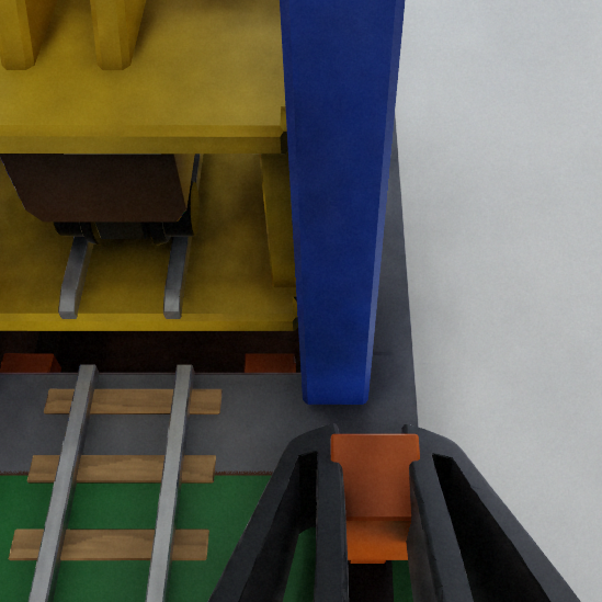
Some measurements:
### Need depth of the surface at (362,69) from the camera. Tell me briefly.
Along the camera's viewing axis, the surface at (362,69) is 0.077 metres out.

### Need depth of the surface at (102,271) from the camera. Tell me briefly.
Along the camera's viewing axis, the surface at (102,271) is 0.139 metres out.

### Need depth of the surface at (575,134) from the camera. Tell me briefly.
Along the camera's viewing axis, the surface at (575,134) is 0.253 metres out.

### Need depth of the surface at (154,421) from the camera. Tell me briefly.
Along the camera's viewing axis, the surface at (154,421) is 0.139 metres out.

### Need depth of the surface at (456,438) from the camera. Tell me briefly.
Along the camera's viewing axis, the surface at (456,438) is 0.192 metres out.

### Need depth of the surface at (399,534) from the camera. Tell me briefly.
Along the camera's viewing axis, the surface at (399,534) is 0.102 metres out.

